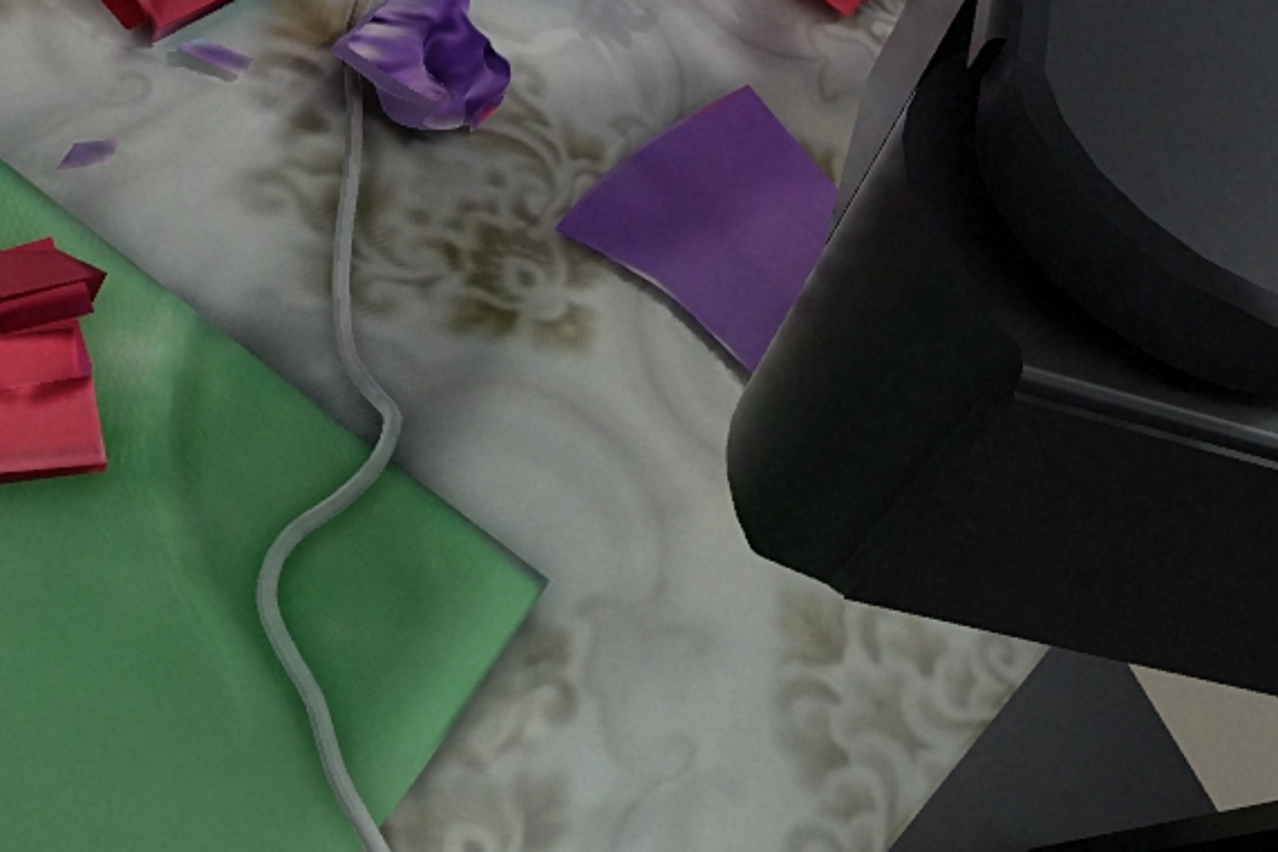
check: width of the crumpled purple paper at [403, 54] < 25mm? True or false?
false
